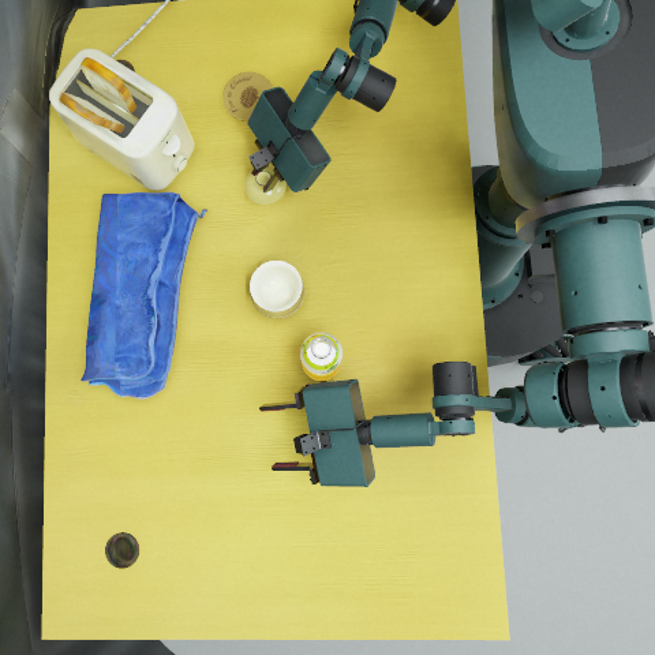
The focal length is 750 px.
1. How big is the blue towel @ x=133, y=309 along its longest side? I need it in m. Reply in plain English.
It comes to about 0.37 meters.
2. Could you tell me the width of the teacup @ x=284, y=284? I need it in m. Reply in plain English.
Around 0.09 meters across.
3. Please tell me the depth of the brown bread slice @ x=89, y=111 as seen from the camera. I need it in m. Reply in plain English.
Depth: 1.20 meters.
4. What's the 3D distance the brown bread slice @ x=89, y=111 to the blue towel @ x=133, y=309? I need it in m. Reply in plain English.
That's roughly 0.34 meters.
5. teleop here, will the blue towel @ x=133, y=309 fit between the pads at 0.1 meters open? Write 1 for yes and 0 for no.
0
